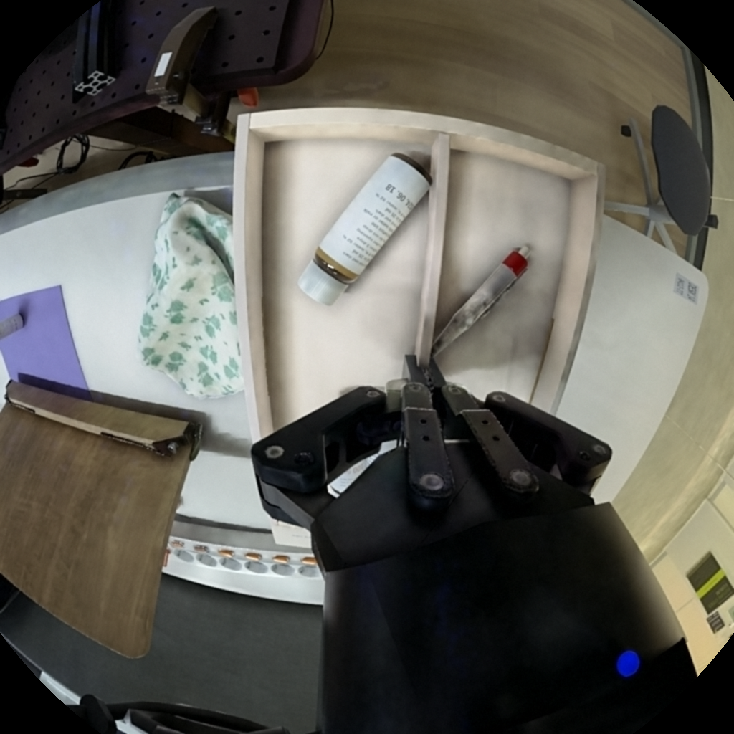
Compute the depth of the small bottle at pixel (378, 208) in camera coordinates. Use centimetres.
12.0
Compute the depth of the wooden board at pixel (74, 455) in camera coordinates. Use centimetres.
24.8
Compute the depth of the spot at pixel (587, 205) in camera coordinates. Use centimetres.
11.9
